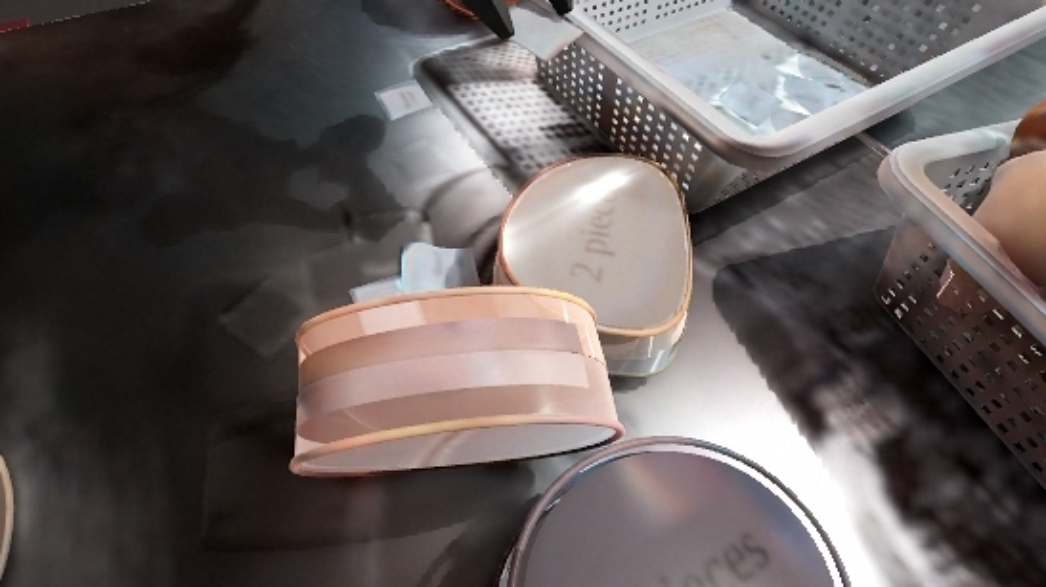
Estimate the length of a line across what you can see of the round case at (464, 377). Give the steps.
Physical span ≈ 14.9 cm
Edge pixels: (298, 392), (605, 365)
Span in pixels = √((605 − 298)² + (392 − 365)²) = 308 px
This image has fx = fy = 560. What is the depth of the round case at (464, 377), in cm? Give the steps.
Depth = focal length × physical span / span in pixels = 560 × 14.9 / 308 = 27.1 cm
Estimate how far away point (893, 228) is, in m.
0.47
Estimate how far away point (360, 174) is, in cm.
49.7
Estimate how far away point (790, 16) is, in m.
0.69
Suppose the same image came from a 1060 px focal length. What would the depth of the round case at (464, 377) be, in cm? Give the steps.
Depth = focal length × physical span / span in pixels = 1060 × 14.9 / 308 = 51.3 cm
